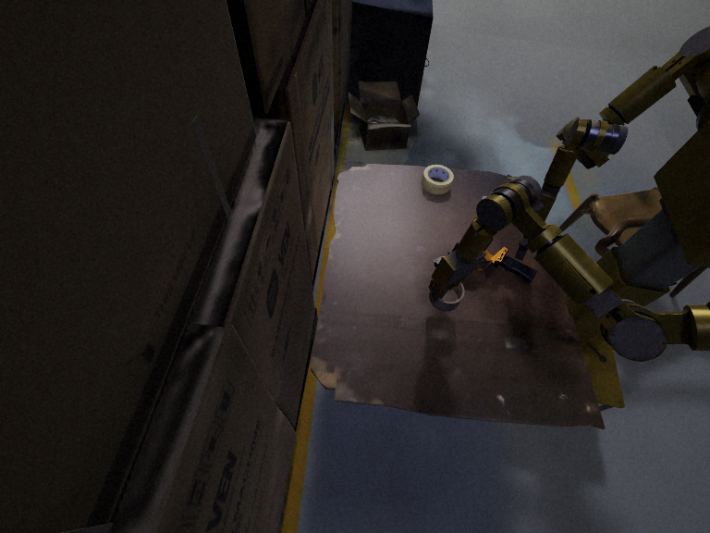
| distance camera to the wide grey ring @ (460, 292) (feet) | 3.1 |
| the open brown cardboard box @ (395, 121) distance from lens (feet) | 8.4 |
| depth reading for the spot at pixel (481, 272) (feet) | 3.6 |
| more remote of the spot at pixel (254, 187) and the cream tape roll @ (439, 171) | cream tape roll @ (439, 171) |
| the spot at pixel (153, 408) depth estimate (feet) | 1.5 |
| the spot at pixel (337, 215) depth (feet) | 4.0 |
